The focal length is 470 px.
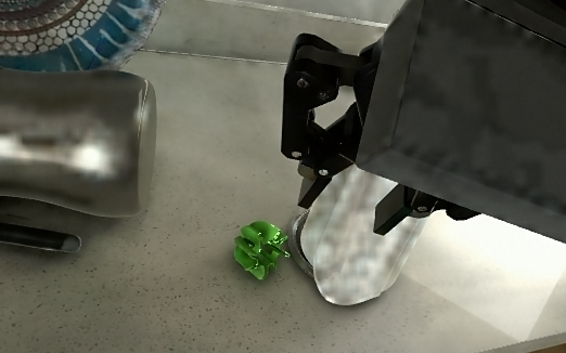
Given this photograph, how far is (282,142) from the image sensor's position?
231 millimetres

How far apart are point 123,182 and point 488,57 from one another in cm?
40.4

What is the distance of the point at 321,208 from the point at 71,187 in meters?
0.25

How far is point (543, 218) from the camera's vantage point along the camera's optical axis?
99mm

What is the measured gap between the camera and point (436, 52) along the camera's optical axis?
9.2cm

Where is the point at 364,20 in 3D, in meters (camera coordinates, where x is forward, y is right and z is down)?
(0.946, 0.168, -0.317)

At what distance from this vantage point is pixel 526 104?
0.09m

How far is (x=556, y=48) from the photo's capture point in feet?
0.33

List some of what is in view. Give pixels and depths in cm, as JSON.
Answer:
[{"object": "steel pitcher", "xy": [68, 144], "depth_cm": 43.2}]

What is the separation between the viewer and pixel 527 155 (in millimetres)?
92

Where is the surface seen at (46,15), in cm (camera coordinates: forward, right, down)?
(63.1, -30.9, -21.1)

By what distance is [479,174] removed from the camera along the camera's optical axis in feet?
0.29

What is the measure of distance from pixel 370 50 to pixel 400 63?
0.358 ft

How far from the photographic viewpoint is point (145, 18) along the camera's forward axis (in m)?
0.67
